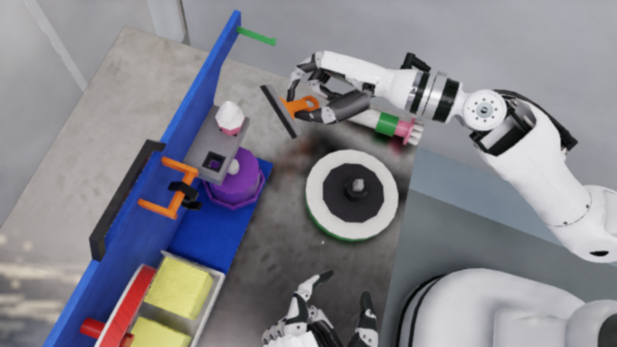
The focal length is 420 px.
[request] Would a 20 cm slot accommodate the green-white disc at (318, 205) widthwise? Write 1 for yes and 0 for no.
[reply] 1
[request] Estimate how far from the lens the drive plate is. I need it in cm. A rough figure will do.
[reply] 61 cm.
[request] Not the length, the width: how wide is the cone brush at (229, 120) in cm? A rough figure will do.
[reply] 3 cm.
